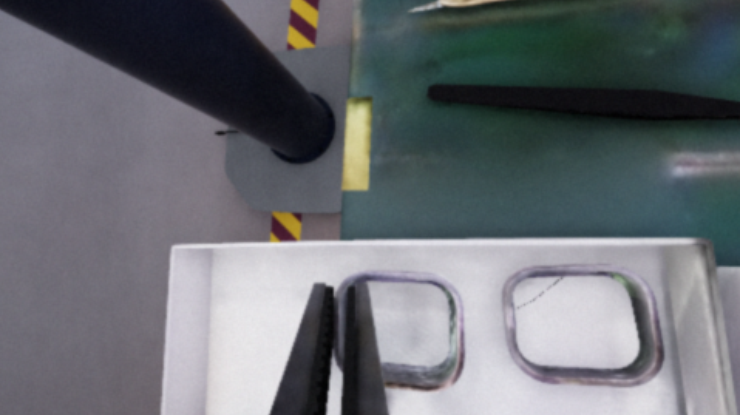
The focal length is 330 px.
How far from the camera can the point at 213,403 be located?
162 mm

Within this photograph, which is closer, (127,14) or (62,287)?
(127,14)

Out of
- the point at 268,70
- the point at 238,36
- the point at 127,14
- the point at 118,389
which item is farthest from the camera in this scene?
the point at 118,389

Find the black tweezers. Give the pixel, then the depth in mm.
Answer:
(590, 102), 134 mm

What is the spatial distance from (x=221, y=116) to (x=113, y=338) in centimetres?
97.0

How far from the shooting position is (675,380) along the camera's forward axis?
0.120 m

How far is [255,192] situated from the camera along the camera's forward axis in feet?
3.130

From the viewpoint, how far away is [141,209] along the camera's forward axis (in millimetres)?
1091

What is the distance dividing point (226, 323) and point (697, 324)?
0.620 feet

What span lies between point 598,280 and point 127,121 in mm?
1436

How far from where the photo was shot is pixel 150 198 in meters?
1.086

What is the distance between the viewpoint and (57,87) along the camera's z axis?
48.46 inches

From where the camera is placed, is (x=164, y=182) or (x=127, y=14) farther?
(x=164, y=182)

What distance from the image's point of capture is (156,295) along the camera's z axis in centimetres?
104.7

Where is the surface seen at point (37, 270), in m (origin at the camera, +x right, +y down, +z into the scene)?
(-1.238, 0.235, 1.172)

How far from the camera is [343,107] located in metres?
0.916

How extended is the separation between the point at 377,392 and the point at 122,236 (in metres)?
1.333

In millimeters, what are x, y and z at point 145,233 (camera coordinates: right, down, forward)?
(-761, 89, 1078)
